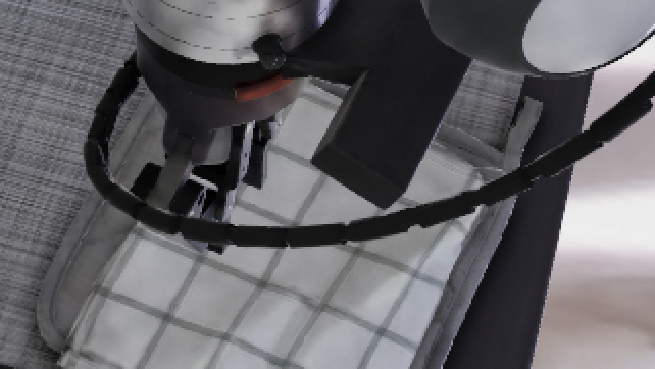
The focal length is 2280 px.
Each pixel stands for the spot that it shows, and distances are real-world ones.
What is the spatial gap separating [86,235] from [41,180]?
48 mm

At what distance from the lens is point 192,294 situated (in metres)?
1.178

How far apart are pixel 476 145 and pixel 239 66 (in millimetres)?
382

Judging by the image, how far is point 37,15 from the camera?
1283 millimetres

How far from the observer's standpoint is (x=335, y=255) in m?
1.194

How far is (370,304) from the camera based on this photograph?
3.864ft

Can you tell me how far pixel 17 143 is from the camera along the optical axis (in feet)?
4.062

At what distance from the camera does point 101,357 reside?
1.159 metres

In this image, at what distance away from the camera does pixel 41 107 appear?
4.104ft

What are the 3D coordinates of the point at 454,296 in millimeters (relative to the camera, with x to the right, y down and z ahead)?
(66, 59, 1191)

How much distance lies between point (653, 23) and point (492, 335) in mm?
440

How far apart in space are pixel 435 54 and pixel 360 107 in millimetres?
41

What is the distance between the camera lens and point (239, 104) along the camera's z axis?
90.1 cm

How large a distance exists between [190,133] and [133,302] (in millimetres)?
269

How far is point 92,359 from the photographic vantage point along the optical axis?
3.801ft

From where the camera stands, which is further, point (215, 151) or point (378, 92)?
point (215, 151)

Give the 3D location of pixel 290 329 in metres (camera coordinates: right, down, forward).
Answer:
(-0.019, 0.074, 1.169)

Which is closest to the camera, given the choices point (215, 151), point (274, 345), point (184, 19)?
point (184, 19)

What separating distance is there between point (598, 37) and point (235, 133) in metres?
0.227

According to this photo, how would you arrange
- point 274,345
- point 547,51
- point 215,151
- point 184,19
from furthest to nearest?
point 274,345
point 215,151
point 184,19
point 547,51

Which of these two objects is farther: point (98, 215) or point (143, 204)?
point (98, 215)

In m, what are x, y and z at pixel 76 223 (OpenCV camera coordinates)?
(-0.132, 0.020, 1.201)

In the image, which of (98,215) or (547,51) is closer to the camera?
(547,51)
